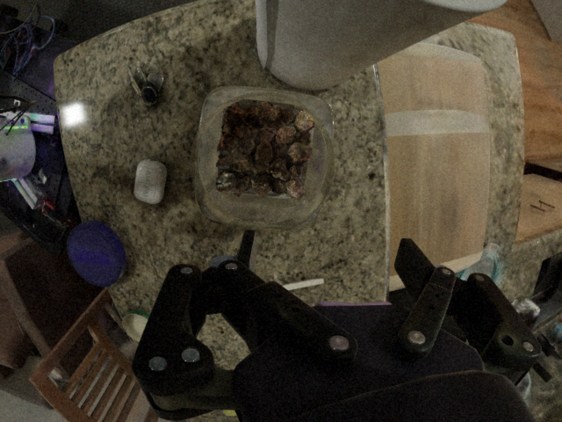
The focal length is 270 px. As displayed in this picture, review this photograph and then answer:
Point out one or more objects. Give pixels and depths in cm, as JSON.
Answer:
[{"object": "wooden chair", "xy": [64, 345], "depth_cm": 58.5}, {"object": "white case", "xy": [151, 185], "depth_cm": 34.2}]

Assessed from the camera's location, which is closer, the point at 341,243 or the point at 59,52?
the point at 341,243

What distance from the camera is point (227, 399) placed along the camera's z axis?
64mm

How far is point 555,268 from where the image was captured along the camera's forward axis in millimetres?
853

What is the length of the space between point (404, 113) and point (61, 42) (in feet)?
2.750

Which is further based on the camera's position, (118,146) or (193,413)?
(118,146)

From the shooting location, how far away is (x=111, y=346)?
79.3 cm

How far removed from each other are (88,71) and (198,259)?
1.125 feet

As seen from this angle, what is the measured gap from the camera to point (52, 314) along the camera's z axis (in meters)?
0.905

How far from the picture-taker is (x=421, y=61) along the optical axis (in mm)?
402

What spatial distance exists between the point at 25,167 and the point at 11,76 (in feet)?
1.051

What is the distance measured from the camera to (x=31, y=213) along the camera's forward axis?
23.18 inches

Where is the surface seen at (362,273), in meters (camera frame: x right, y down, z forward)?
(0.132, 0.102, 0.423)

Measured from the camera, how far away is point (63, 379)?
0.888 meters

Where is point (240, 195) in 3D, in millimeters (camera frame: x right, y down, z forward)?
(-50, -19, 334)

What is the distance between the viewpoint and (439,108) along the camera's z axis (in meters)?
0.429

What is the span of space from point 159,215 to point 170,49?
0.239m
